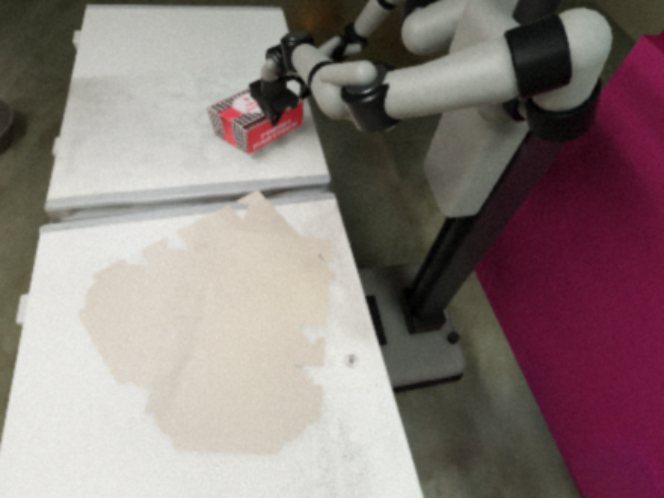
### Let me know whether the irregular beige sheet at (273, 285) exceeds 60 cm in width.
No

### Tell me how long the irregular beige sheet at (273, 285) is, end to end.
Best guess, 43.1 cm.

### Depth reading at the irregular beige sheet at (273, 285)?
Maybe 86.8 cm.

